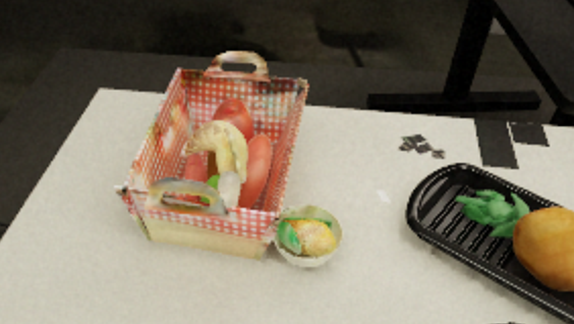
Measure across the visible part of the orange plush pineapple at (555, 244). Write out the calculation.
True size ≈ 8.4 cm
Opposite edges: (539, 281), (572, 209)
Size in pixels = sqrt((572 - 539)^2 + (281 - 209)^2) = 79 px
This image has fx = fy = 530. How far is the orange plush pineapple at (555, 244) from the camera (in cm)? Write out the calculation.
Distance from the camera = focal length * true size / size in pixels = 530 * 8.4 / 79 = 56.4 cm
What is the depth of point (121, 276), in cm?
61.3
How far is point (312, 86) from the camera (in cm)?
221.1
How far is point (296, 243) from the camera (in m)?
0.582
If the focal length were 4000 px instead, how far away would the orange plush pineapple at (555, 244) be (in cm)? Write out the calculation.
Distance from the camera = focal length * true size / size in pixels = 4000 * 8.4 / 79 = 425.3 cm
